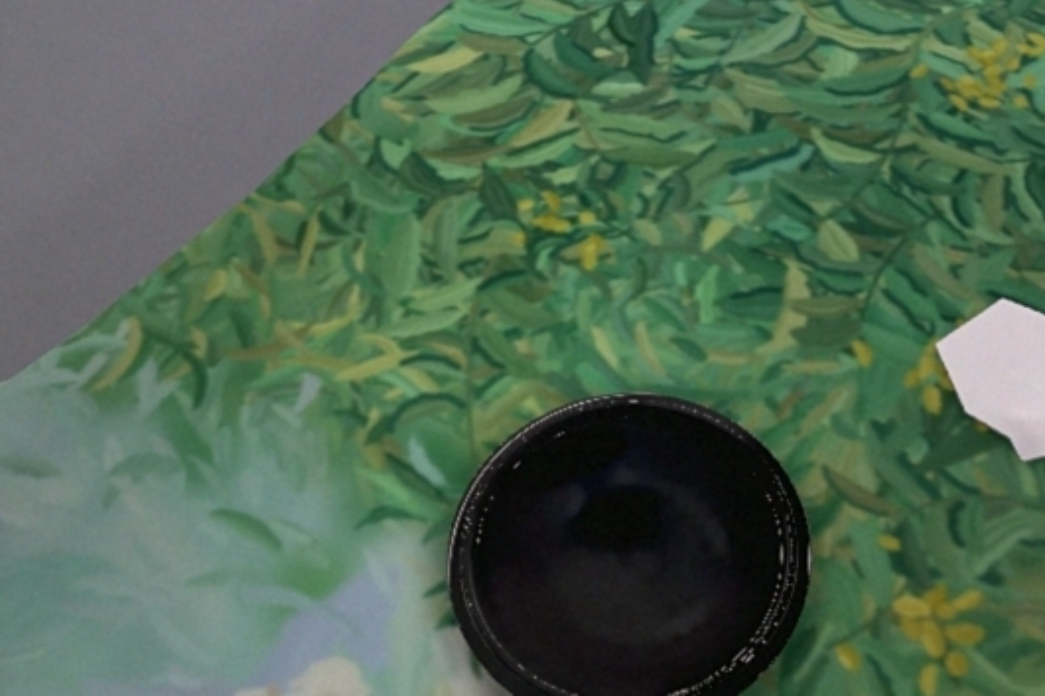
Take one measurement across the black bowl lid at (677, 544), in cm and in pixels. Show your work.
Physical size: about 13.0 cm
Edges: (448, 544), (811, 544)
Apparent size = 811 - 448 = 363 px
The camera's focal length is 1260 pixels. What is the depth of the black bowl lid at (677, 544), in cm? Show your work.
Depth = focal length * physical size / apparent size = 1260 * 13.0 / 363 = 45.1 cm
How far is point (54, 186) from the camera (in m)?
1.646
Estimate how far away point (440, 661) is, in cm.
43.7
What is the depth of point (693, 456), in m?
0.480
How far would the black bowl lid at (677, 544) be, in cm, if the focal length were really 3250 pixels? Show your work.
Depth = focal length * physical size / apparent size = 3250 * 13.0 / 363 = 116.4 cm
